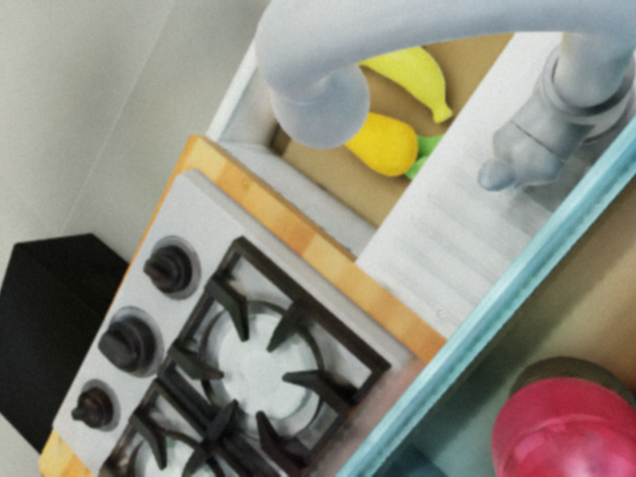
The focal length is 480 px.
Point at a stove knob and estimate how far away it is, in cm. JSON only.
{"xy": [92, 411], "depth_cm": 40.4}
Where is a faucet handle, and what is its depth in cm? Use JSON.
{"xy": [521, 163], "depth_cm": 22.4}
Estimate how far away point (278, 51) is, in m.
0.102
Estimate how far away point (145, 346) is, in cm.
38.1
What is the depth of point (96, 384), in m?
0.421
